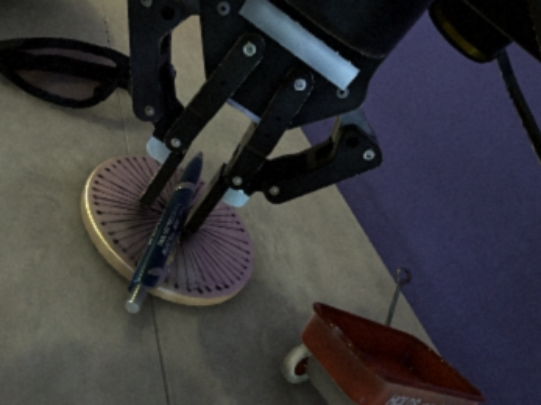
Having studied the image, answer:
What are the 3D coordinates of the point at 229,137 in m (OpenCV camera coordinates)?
(-0.035, -0.055, 0.381)

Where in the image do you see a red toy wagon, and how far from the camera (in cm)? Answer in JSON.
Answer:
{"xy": [382, 379], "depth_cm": 17.8}

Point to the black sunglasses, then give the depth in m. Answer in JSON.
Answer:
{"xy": [47, 69], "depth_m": 0.254}

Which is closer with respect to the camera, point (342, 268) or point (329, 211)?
point (342, 268)

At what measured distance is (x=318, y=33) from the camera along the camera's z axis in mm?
184

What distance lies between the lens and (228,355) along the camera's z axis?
0.215m

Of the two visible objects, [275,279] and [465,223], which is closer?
[275,279]

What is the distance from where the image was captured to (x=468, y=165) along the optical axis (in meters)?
0.369

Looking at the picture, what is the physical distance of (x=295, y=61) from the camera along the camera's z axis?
0.190 m

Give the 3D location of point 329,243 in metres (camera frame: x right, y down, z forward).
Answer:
(0.044, 0.031, 0.354)

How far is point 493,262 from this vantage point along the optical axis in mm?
342

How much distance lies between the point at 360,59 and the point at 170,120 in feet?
0.295

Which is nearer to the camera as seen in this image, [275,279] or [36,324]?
[36,324]

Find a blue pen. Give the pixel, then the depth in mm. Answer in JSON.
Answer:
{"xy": [162, 237], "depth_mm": 215}

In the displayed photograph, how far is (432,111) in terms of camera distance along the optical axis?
1.316ft

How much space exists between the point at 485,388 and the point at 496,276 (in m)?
0.077

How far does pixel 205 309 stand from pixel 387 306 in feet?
0.535

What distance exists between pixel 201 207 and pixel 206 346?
0.221 ft

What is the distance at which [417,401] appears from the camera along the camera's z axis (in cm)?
20.0

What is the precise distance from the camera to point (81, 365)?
169 mm
